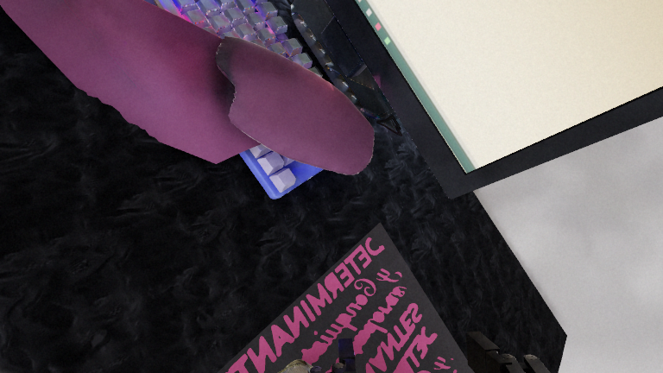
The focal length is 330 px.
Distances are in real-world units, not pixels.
The estimated distance from the spot at pixel (110, 186) to the spot at pixel (473, 1) is 32 cm.
The spot at pixel (306, 215) and the spot at pixel (73, 176) are 19 cm apart.
Of the spot at pixel (649, 92) and the spot at pixel (473, 1), the camera is closer to the spot at pixel (649, 92).
The z-distance from the camera to the spot at pixel (73, 176) is 24 cm.
The z-distance from the camera to the spot at pixel (306, 215) is 33 cm.
Along the camera's viewing axis, the spot at pixel (110, 186) is 25 cm out.
